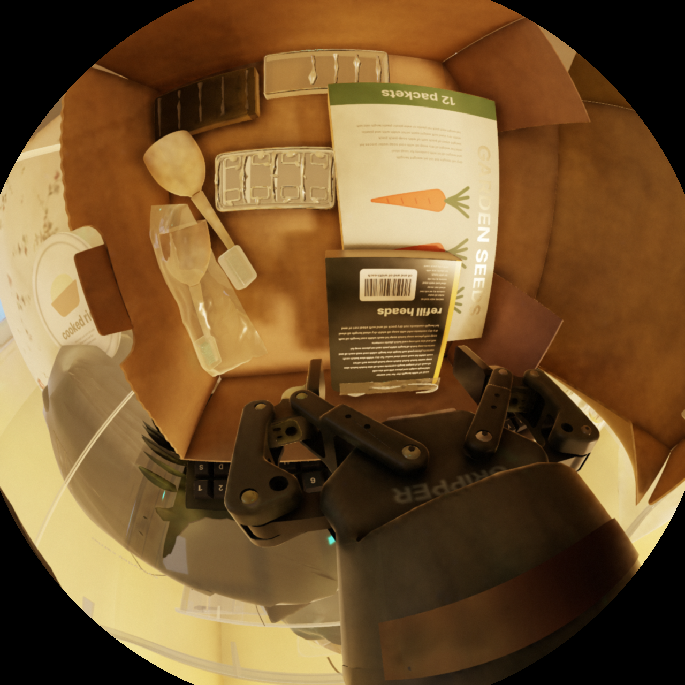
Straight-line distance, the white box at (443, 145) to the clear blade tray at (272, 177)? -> Somewhere around 110mm.
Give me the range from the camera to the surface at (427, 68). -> About 106mm from the camera.
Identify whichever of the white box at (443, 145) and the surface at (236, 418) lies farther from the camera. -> My answer is the surface at (236, 418).
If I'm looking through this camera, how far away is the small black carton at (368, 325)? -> The depth is 161mm.
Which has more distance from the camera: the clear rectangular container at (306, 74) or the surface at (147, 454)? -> the surface at (147, 454)
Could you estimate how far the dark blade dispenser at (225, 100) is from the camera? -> I'd estimate 102mm.
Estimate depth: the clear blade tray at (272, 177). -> Around 138mm.
